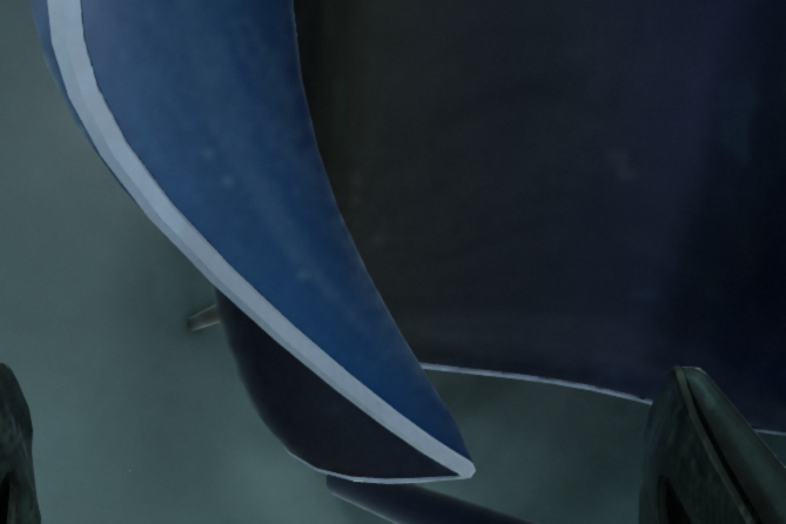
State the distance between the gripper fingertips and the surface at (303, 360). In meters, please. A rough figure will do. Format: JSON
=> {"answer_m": 0.12}
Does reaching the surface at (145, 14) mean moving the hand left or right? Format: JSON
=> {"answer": "left"}
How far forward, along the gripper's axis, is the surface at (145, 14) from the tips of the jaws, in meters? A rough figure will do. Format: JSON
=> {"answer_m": 0.10}
